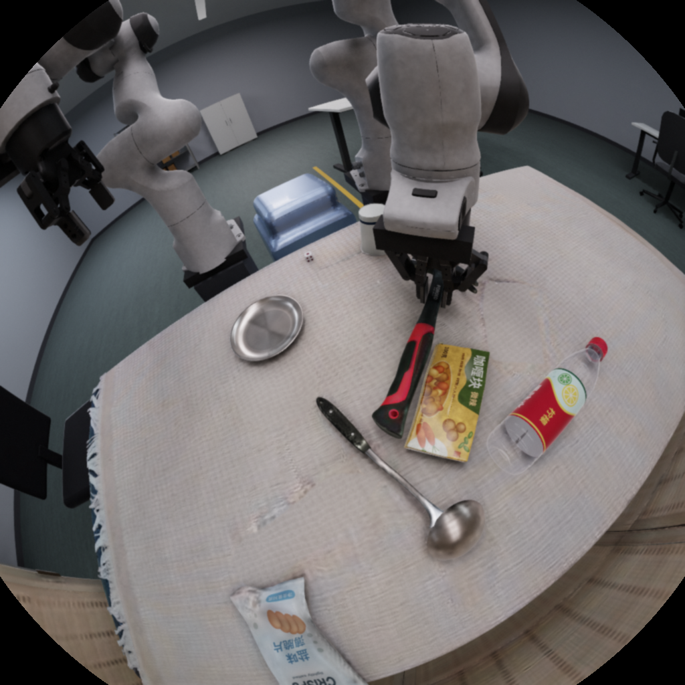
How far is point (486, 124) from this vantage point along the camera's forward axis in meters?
0.218

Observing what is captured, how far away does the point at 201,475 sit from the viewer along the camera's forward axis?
355 millimetres

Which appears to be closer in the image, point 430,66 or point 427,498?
point 430,66

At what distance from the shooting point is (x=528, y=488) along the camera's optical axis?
25.3 cm

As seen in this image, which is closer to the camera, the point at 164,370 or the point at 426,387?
the point at 426,387

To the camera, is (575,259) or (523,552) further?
(575,259)

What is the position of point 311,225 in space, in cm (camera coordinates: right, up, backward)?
(-8.4, 31.7, -72.9)

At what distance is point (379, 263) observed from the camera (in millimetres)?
510

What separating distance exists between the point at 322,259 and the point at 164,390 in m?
0.403

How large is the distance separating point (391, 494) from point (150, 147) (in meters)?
0.689

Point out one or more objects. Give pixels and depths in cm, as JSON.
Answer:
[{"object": "round steel dish", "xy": [269, 314], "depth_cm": 50.0}, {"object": "light blue snack bag", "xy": [287, 638], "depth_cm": 19.4}, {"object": "steel ladle", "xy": [465, 522], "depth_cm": 22.3}, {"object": "clear plastic bottle", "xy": [538, 417], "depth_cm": 24.3}]

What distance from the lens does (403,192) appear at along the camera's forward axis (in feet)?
0.713

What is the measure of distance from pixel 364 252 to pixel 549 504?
0.512 m

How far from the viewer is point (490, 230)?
50.4 centimetres

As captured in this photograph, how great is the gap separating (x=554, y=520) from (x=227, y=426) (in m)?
0.461

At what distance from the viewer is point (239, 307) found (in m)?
0.533

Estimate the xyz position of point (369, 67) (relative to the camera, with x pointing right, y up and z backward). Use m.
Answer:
(0.054, 0.548, -0.379)

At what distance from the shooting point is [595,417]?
0.267 metres
